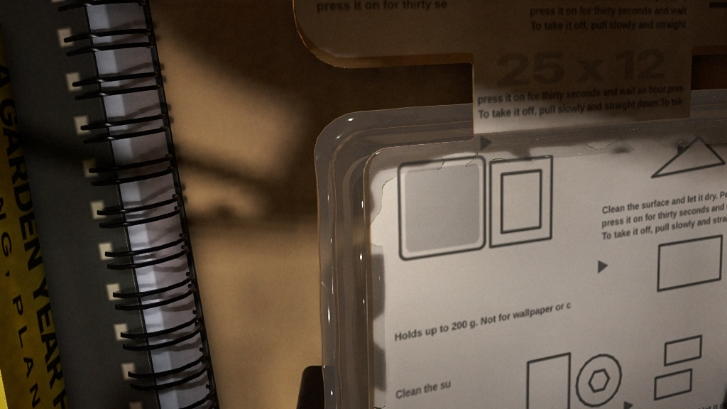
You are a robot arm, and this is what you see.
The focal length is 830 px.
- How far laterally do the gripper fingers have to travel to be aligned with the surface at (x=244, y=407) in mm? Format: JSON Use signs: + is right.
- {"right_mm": -59}
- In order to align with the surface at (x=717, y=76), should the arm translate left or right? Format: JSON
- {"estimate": "right"}
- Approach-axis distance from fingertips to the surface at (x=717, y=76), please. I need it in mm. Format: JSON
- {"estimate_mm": 11}
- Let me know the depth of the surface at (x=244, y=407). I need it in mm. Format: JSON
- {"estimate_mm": 185}
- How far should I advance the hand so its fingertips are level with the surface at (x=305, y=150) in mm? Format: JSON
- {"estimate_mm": 14}
